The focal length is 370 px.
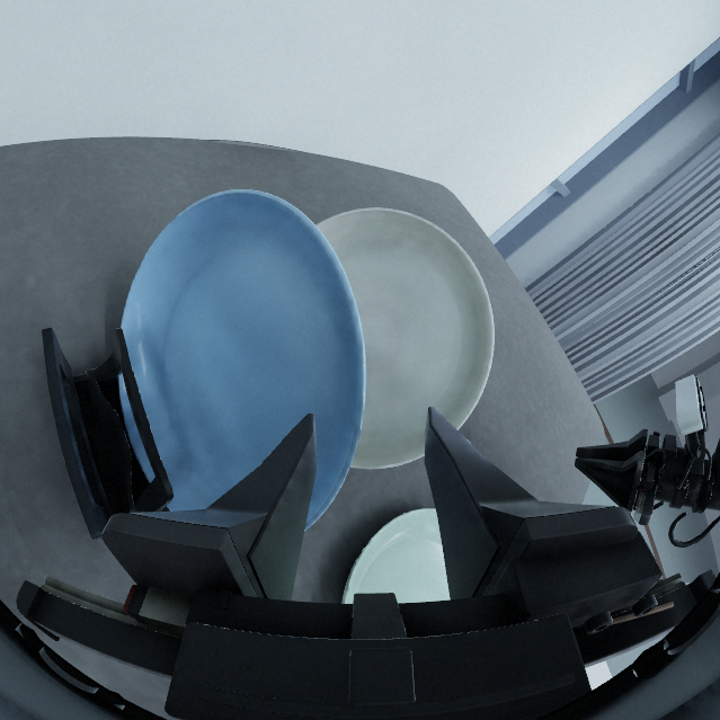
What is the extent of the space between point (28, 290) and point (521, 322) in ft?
2.639

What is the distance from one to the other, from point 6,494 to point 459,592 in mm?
274

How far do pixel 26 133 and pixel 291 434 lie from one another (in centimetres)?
50.3

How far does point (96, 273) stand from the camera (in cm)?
26.7

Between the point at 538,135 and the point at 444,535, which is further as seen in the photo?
the point at 538,135

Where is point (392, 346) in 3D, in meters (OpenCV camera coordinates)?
(0.025, -0.010, 0.282)

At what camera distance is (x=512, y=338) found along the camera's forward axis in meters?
0.661

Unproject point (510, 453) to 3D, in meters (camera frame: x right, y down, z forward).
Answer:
(0.214, 0.133, 0.482)

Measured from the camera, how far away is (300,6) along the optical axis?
1.013 feet

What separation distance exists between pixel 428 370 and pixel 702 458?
0.279 metres

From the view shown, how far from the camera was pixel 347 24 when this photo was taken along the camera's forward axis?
14.29 inches

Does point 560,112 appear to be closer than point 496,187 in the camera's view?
Yes

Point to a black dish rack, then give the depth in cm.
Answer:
(89, 436), 20.5 cm

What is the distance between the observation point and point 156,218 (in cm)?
33.3

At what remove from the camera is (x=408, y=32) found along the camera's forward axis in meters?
0.410

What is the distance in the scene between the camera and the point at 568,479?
0.549 meters

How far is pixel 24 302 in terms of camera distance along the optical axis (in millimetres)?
214

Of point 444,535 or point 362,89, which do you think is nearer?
point 444,535
